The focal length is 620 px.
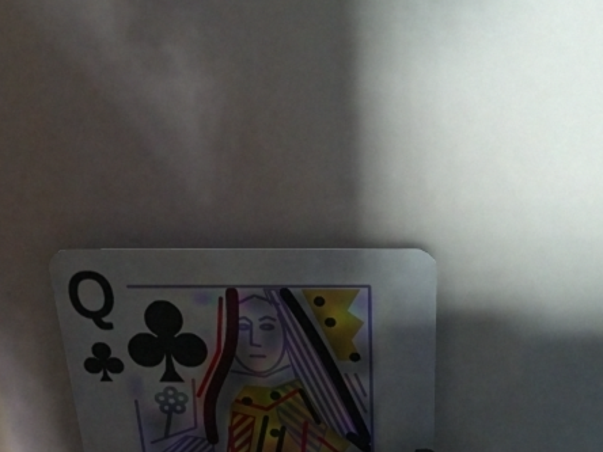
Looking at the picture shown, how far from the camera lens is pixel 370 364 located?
97 millimetres

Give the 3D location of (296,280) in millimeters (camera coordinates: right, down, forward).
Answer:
(0, 8, 93)

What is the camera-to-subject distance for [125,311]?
0.325 ft

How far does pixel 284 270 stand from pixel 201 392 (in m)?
0.025

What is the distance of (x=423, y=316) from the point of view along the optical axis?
93 millimetres

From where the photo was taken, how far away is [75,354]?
103mm

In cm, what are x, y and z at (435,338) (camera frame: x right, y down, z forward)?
(2.1, 1.7, 9.4)

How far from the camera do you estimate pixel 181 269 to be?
0.095m

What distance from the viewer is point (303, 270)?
0.303ft

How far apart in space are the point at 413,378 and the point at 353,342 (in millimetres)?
11

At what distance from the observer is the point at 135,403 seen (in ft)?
0.346

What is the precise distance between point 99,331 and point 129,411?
0.015 m

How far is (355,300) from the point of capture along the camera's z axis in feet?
0.305

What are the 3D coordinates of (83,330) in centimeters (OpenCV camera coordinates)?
(-3.2, 1.5, 10.1)

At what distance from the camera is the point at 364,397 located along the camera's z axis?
99 mm
